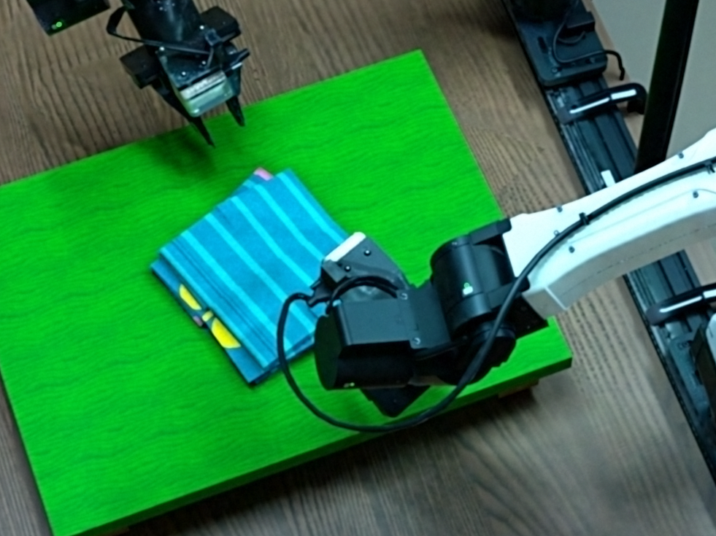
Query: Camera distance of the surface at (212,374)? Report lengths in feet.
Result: The distance between the lens and the surface at (212,374) is 5.7 feet.
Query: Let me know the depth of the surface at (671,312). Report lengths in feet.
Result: The surface at (671,312) is at a depth of 5.9 feet.
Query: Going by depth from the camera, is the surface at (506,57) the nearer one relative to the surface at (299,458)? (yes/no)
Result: no
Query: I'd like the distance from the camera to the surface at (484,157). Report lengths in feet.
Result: In this image, the depth of the surface at (484,157) is roughly 6.3 feet.
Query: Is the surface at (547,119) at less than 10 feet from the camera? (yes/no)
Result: yes
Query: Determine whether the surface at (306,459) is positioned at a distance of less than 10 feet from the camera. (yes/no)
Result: yes
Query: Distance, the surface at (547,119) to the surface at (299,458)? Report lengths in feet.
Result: The real-world distance between the surface at (547,119) and the surface at (299,458) is approximately 1.5 feet.
